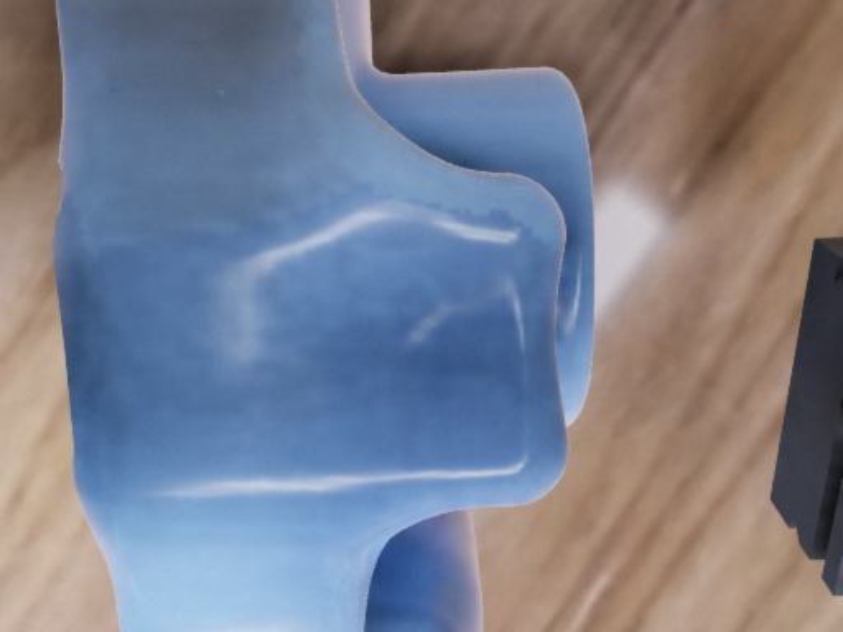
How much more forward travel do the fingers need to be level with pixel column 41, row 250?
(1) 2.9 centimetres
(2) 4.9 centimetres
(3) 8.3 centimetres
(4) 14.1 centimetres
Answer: 2
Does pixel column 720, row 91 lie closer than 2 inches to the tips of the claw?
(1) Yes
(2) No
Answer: 2
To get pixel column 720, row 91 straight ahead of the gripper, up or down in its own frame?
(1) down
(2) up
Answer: 2
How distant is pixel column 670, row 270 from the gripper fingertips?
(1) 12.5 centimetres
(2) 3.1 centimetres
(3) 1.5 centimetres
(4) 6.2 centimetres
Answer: 4
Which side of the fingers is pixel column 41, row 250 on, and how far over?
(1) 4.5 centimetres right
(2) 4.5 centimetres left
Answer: 2
